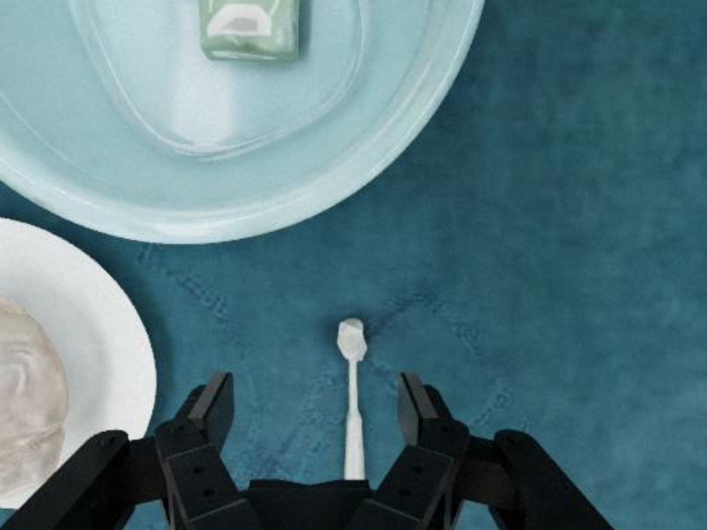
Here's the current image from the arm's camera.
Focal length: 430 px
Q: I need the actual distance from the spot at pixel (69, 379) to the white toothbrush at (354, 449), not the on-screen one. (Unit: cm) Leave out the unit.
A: 21.0
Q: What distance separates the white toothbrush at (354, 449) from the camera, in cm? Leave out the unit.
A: 31.3
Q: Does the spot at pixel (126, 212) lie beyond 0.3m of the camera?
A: No
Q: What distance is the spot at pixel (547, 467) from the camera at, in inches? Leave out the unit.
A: 4.7
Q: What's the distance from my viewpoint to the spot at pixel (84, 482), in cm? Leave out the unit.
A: 10.5
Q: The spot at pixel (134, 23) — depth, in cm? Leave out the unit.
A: 25.1
